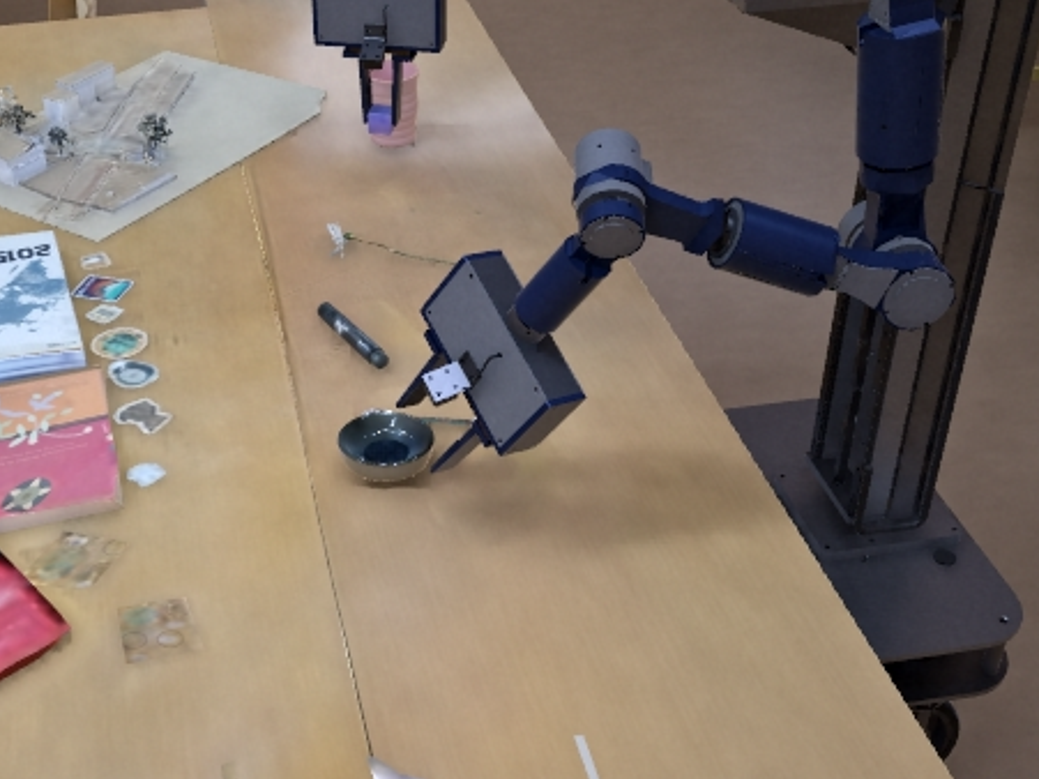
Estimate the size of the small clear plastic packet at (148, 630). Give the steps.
Physical size: about 6.2 cm
Edges: (122, 635), (195, 622)
Apparent size = sqrt((195 - 122)^2 + (635 - 622)^2) = 74 px
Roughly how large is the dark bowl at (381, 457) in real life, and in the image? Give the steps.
Physical size: about 9.0 cm
Edges: (339, 447), (432, 447)
Apparent size = 432 - 339 = 93 px
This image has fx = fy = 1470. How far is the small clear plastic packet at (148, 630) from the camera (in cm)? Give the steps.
Distance = focal length * physical size / apparent size = 1470 * 6.2 / 74 = 123.2 cm
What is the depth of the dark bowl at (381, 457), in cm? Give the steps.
Distance = focal length * physical size / apparent size = 1470 * 9.0 / 93 = 142.3 cm
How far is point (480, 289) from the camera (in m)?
1.237
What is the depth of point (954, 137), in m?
1.560
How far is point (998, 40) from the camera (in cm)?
153.7
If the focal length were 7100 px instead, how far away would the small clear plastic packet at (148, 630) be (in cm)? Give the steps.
Distance = focal length * physical size / apparent size = 7100 * 6.2 / 74 = 594.9 cm
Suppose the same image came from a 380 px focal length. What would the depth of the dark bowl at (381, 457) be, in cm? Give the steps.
Distance = focal length * physical size / apparent size = 380 * 9.0 / 93 = 36.8 cm
